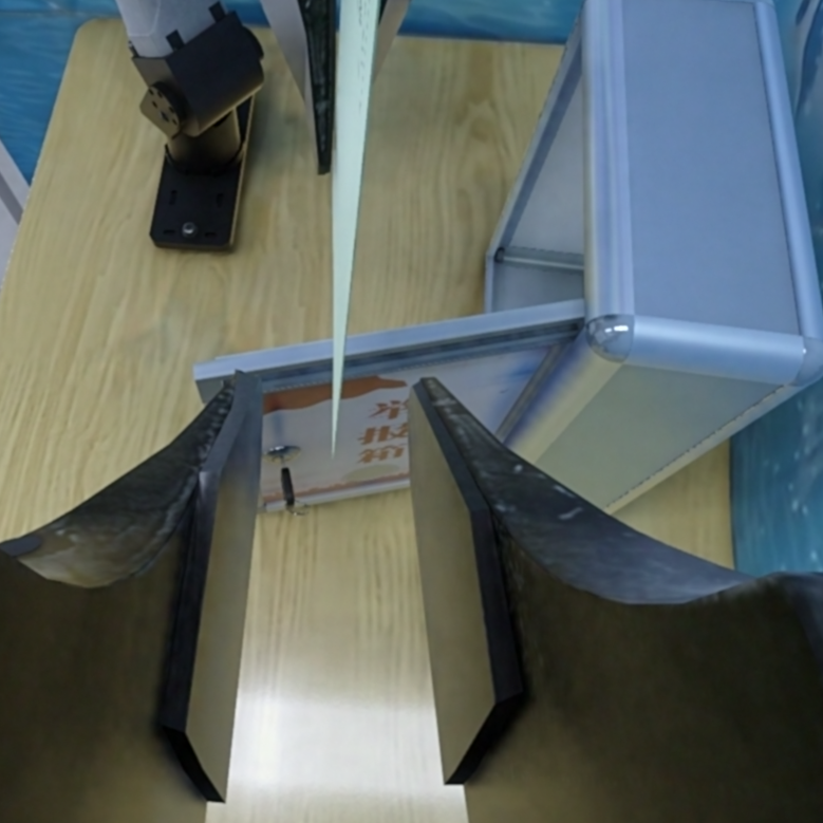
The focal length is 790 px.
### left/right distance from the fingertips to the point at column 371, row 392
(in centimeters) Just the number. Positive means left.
-2.6

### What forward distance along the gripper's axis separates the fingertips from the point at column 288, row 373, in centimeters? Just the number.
11.2

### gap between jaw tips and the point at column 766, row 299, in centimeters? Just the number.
26.0

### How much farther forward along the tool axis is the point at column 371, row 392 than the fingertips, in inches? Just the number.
5.0

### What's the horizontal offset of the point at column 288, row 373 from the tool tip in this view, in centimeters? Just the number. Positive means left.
1.4

